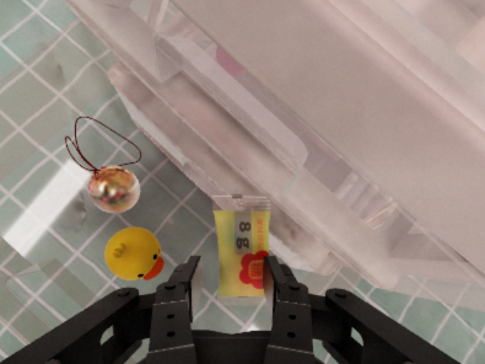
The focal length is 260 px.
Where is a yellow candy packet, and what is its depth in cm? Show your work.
Location: (240, 240)
Edge pixels: (241, 195), (241, 306)
Apparent size = 306 - 195 = 111 px
Real size ≈ 7.2 cm
Depth = focal length × real size / apparent size = 260 × 7.2 / 111 = 16.9 cm
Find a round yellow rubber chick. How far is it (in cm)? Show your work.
Location: (136, 257)
Edge pixels: (126, 227), (139, 278)
Apparent size = √((139 - 126)² + (278 - 227)²) = 53 px
Real size ≈ 3.0 cm
Depth = focal length × real size / apparent size = 260 × 3.0 / 53 = 14.7 cm
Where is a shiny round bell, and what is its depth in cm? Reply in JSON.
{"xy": [107, 193], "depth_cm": 14.6}
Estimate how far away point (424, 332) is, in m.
0.26
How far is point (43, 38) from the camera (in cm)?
25.1
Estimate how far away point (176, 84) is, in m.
0.12
